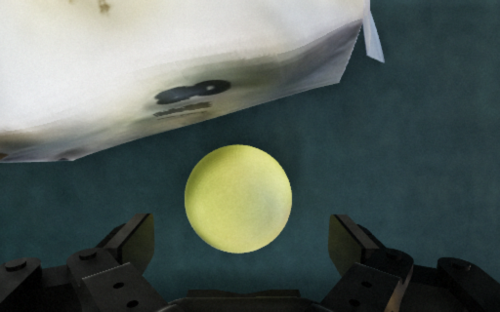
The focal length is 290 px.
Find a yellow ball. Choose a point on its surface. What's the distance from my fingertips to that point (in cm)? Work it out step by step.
Where the fingertips would meet: at (242, 227), depth ~ 14.7 cm
Yellow ball: at (237, 190), depth ~ 15.2 cm
Ahead = object depth - fingertip depth = 15.2 - 14.7 = 0.5 cm
Right of the fingertips ~ -0.2 cm
Down from the fingertips ~ -1.8 cm
Total distance = sqrt(ahead**2 + right**2 + down**2) = sqrt(0.5**2 + (-0.2)**2 + (-1.8)**2) = 1.9 cm
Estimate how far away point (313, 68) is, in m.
0.149
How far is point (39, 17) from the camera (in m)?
0.102
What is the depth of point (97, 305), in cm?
6.4
